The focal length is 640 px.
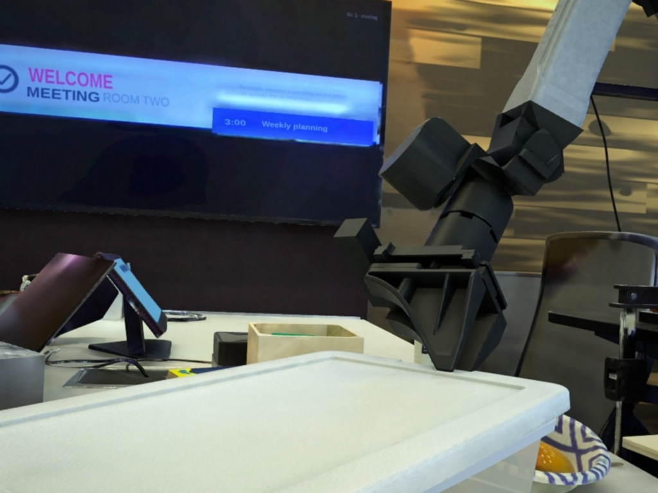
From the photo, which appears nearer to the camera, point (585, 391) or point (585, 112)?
point (585, 112)

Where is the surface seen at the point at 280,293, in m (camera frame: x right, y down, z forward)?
(-0.153, 0.147, 2.033)

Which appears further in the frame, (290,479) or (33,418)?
(33,418)

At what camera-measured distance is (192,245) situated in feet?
6.51

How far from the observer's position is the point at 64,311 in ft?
2.62

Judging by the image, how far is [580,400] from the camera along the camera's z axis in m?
1.24

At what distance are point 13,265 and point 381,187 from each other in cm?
113.1

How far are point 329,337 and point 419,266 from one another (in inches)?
11.75

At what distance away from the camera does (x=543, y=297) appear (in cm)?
144.0

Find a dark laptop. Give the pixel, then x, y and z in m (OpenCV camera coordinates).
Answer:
[64, 279], at (-0.378, 0.047, 0.919)

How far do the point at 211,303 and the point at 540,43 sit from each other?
60.89 inches

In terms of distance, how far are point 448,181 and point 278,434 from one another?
12.30 inches

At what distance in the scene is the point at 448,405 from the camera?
363mm

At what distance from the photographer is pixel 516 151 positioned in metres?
0.56

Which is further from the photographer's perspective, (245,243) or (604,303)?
(245,243)

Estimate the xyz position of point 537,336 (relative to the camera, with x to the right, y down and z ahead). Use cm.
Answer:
(46.5, 20.0, 143.3)

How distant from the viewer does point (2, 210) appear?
189.1 centimetres

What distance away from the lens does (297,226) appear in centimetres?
204.2
